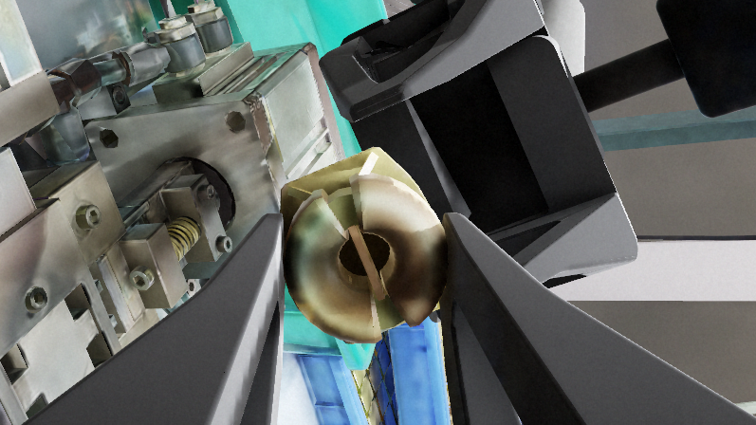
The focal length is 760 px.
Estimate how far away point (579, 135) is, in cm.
22.6
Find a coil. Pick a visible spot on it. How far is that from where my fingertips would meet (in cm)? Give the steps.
Where the fingertips would meet: at (361, 242), depth ≈ 12.9 cm
Coil: at (357, 271), depth ≈ 13.4 cm
Ahead = object depth − fingertip depth = 13.4 − 12.9 = 0.5 cm
Right of the fingertips ≈ -0.1 cm
Down from the fingertips ≈ 0.6 cm
Total distance = √(ahead² + right² + down²) = √(0.5² + (-0.1)² + 0.6²) = 0.8 cm
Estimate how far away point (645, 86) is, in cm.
25.1
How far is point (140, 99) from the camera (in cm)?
39.7
